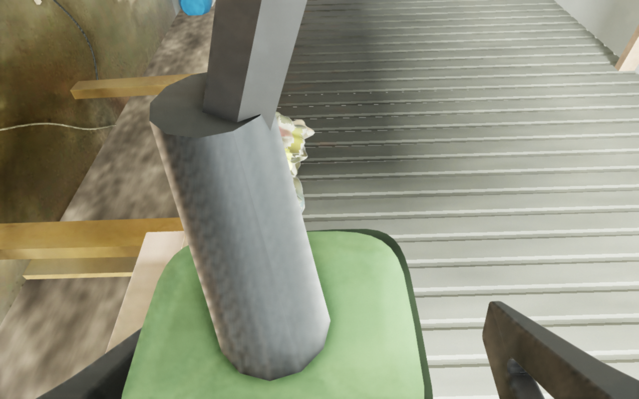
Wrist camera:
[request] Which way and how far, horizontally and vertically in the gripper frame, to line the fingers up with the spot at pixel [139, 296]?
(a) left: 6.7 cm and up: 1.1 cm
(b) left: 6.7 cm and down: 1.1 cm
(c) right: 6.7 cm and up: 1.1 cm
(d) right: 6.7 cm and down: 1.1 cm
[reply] b
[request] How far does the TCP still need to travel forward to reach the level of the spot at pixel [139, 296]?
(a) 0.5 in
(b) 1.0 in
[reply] b
